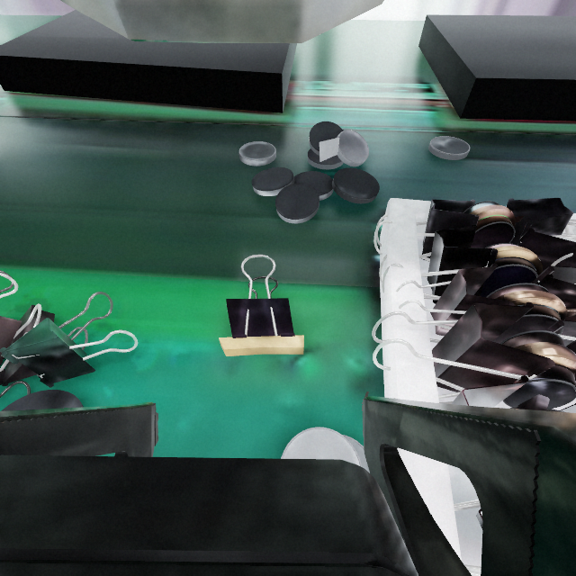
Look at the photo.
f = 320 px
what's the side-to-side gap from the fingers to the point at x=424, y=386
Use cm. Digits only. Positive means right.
+7.2
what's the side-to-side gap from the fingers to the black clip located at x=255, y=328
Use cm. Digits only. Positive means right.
-1.2
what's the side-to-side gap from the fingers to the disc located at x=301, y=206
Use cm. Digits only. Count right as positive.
+2.0
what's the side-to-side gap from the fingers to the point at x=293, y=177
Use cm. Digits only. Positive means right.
+1.4
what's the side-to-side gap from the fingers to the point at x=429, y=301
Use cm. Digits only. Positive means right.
+10.0
